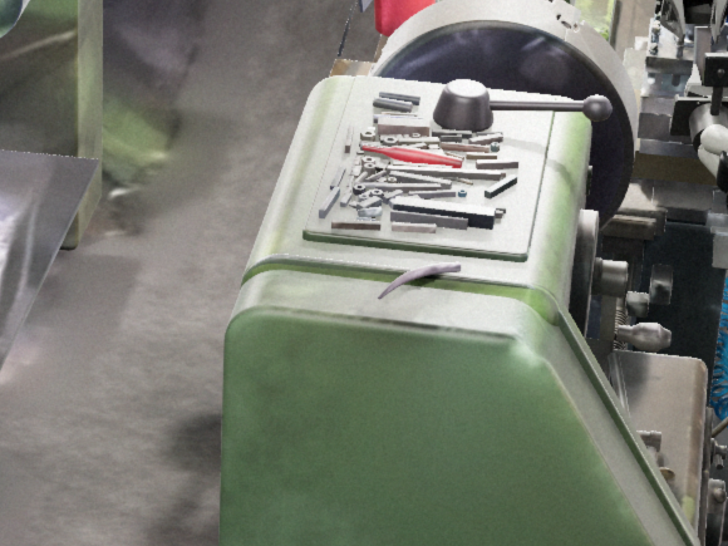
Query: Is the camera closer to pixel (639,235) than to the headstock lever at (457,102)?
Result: Nope.
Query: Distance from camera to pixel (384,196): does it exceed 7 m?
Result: Nope.
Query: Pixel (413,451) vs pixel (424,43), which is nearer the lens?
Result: The closer one is pixel (413,451).
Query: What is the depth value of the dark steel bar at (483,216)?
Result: 3.42 m or so.
